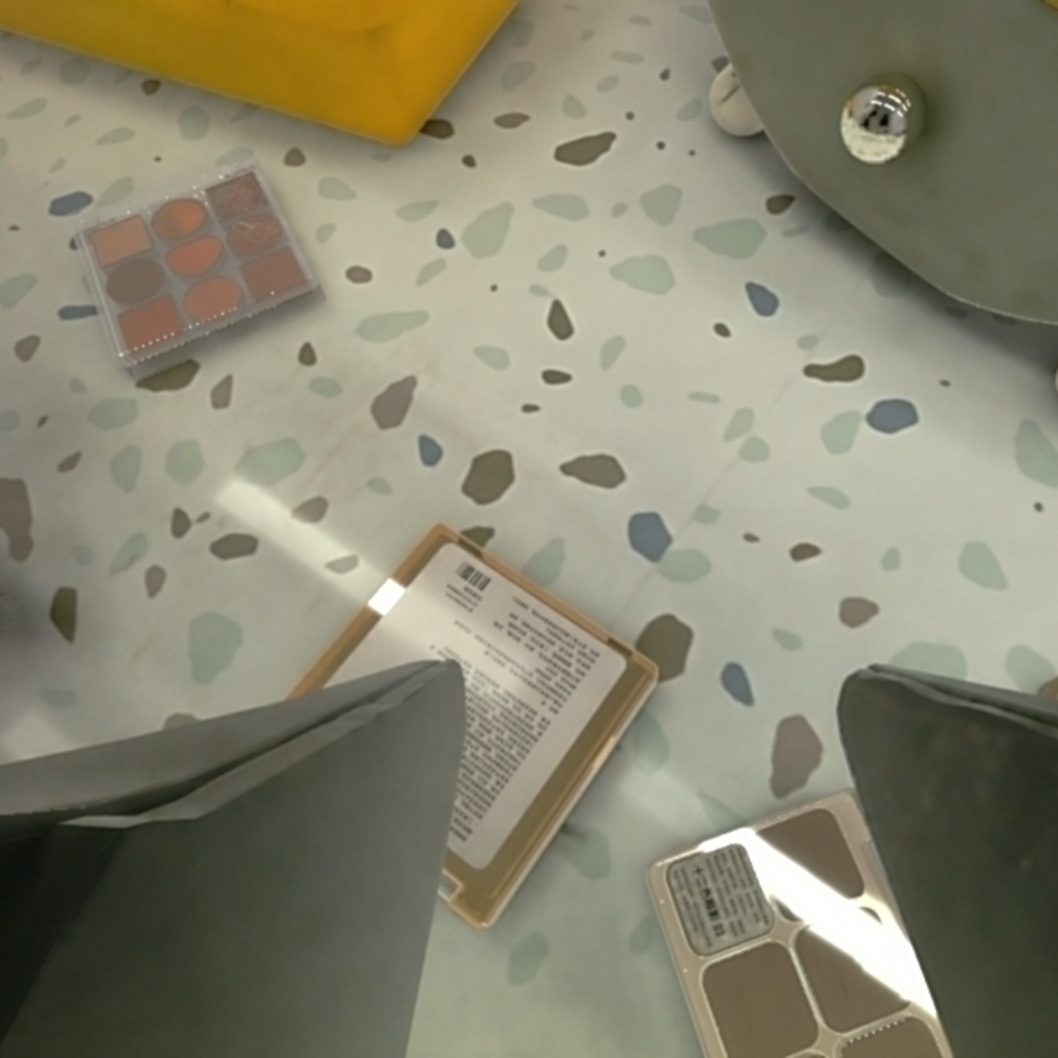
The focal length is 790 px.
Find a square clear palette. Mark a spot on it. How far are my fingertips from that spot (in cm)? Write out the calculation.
Where the fingertips would meet: at (654, 630), depth ≈ 10.0 cm
Square clear palette: at (184, 262), depth ≈ 25.6 cm
Forward = object depth - fingertip depth = 25.6 - 10.0 = 15.6 cm
Right of the fingertips ≈ -13.8 cm
Down from the fingertips ≈ -9.9 cm
Total distance = √(forward² + right² + down²) = √(15.6² + (-13.8)² + (-9.9)²) = 23.1 cm
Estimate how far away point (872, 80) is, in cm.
19.6
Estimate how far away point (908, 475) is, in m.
0.23
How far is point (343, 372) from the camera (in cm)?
24.9
